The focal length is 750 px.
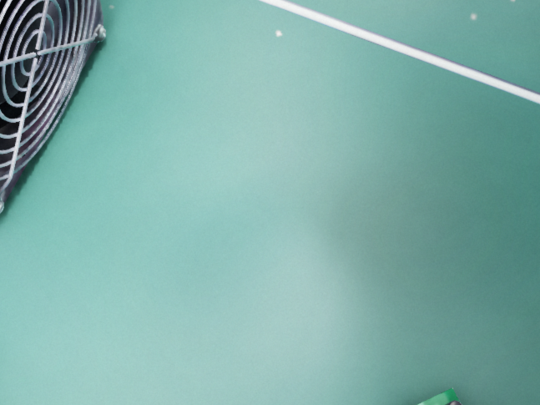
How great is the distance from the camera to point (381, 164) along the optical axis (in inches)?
14.42

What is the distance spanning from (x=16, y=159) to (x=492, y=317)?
0.724 ft

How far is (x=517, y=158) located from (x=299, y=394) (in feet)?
0.53

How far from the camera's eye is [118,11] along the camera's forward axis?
15.31 inches

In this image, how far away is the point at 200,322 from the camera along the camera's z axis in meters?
0.33

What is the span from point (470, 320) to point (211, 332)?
0.380 ft

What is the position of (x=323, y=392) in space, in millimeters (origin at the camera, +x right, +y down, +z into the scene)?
(23, 81, 319)

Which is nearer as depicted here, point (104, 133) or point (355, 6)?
point (104, 133)

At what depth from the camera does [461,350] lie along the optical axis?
332 millimetres

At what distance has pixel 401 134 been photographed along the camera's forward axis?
374 millimetres

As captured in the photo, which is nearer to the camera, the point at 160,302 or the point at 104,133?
the point at 160,302

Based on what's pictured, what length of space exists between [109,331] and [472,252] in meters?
0.17

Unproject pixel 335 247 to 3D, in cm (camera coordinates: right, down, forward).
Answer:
(3.0, 2.1, 34.7)

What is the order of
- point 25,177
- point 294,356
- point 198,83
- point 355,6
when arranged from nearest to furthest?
point 294,356, point 25,177, point 198,83, point 355,6

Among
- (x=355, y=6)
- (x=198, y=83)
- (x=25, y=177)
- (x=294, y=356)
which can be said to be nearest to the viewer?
(x=294, y=356)

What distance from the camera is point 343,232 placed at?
35.0cm

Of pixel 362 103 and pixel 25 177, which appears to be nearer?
pixel 25 177

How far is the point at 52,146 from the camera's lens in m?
0.35

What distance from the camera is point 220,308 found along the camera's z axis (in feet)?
1.08

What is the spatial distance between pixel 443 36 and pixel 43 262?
0.23m

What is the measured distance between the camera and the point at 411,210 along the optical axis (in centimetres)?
35.8

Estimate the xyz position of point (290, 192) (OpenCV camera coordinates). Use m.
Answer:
(0.009, -0.005, 0.356)

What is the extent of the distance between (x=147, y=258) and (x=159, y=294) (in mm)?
18
